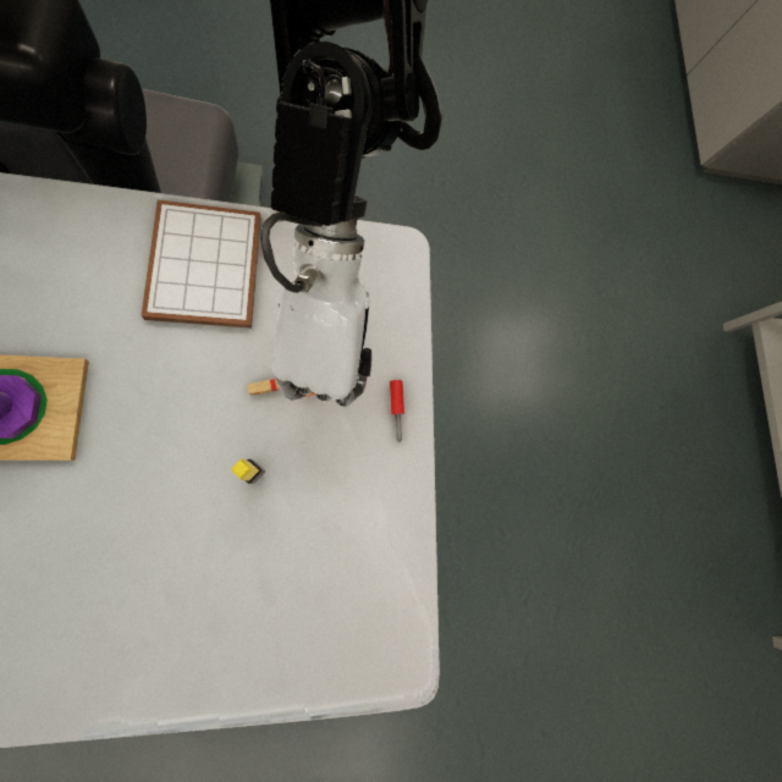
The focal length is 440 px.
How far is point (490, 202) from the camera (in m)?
1.464
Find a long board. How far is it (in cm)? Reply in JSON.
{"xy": [55, 418], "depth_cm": 46.7}
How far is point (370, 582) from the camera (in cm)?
50.5
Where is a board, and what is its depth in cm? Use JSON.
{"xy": [188, 248], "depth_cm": 53.0}
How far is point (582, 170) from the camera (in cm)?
156.7
